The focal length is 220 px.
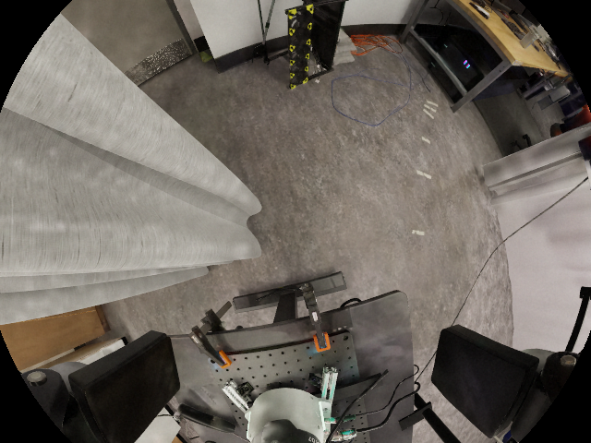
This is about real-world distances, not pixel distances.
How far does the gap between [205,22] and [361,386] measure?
1715mm

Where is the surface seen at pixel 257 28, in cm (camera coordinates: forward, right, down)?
(101.1, -25.2, -127.3)

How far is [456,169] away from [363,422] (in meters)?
1.63

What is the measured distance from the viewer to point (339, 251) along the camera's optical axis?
3.939 ft

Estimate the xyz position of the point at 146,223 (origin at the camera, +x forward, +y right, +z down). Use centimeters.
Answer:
(27.9, -22.9, 0.4)

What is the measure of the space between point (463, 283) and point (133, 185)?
1.82 metres

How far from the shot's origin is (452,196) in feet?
4.08

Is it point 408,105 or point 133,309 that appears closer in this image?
point 133,309

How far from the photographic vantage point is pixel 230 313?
1.16m

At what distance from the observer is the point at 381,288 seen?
118.8cm

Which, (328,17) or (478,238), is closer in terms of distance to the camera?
(328,17)

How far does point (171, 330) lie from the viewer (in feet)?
3.73

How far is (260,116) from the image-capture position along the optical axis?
125.7 centimetres

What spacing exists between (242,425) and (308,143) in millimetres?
1337

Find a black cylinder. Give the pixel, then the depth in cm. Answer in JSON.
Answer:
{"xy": [214, 425], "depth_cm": 33.1}

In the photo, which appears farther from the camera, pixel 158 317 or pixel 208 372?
pixel 158 317

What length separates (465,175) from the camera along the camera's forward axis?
1261 millimetres

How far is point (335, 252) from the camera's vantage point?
1200 mm
